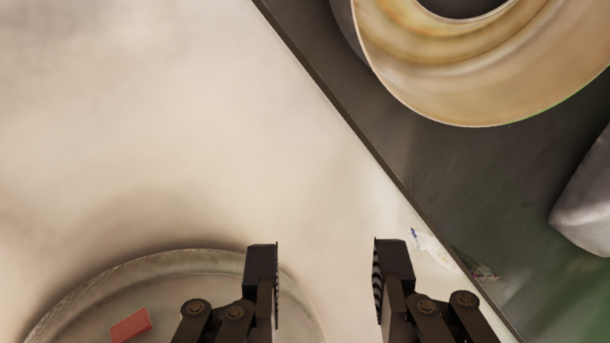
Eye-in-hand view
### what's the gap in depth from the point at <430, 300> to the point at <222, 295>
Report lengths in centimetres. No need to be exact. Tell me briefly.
by 19 centimeters

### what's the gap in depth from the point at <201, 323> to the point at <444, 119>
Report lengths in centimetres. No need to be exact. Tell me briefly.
by 19 centimeters

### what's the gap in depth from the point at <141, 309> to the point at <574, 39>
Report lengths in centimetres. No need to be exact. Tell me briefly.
by 6 centimeters

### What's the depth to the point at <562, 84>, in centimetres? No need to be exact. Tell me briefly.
Somewhere near 36 centimeters.

